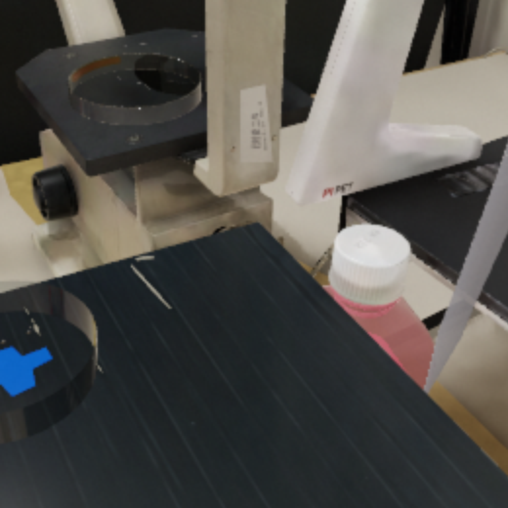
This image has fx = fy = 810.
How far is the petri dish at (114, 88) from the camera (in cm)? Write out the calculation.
Physical span ~ 9.1 cm
Edge pixels: (68, 88), (200, 88)
Span in the image = 200 - 68 = 132 px
Depth = focal length * physical span / span in the image = 810 * 9.1 / 132 = 55.8 cm
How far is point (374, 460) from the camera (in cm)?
34.2
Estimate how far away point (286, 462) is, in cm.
33.9
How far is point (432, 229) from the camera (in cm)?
48.4
